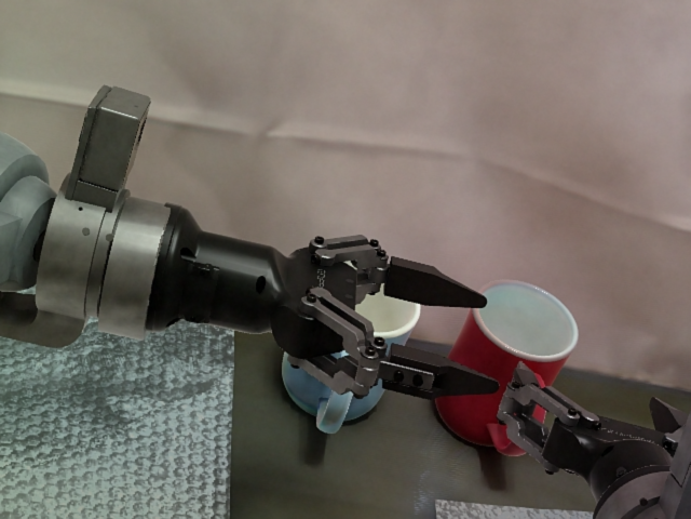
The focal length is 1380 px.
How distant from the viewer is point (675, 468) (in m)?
0.675

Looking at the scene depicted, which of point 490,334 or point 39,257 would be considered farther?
point 490,334

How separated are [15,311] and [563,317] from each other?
421 mm

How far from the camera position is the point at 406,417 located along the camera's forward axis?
3.341 ft

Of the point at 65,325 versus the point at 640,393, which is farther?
the point at 640,393

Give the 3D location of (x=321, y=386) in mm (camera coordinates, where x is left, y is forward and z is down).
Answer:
(17, 967, 89)

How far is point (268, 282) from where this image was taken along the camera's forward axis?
725 mm

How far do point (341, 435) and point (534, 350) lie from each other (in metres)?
0.161

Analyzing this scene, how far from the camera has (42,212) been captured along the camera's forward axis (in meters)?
0.724

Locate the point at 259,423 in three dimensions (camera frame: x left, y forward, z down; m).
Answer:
(0.061, 0.974, 0.115)

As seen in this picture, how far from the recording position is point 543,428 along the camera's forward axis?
0.823 meters

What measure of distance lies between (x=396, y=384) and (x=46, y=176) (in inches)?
8.95

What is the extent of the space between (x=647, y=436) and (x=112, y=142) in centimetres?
35.6

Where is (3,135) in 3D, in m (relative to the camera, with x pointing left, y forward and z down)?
(0.182, 0.736, -0.066)

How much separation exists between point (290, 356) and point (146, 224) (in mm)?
101

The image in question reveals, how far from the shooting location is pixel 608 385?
3.636 feet

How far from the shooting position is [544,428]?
0.824m

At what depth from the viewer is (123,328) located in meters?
0.723

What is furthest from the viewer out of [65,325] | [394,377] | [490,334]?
[490,334]

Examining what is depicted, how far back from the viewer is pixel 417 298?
0.804 meters

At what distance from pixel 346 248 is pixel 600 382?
0.401 m

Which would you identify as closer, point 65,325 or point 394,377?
point 394,377

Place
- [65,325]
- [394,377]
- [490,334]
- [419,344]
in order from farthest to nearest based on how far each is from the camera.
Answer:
[419,344], [490,334], [65,325], [394,377]
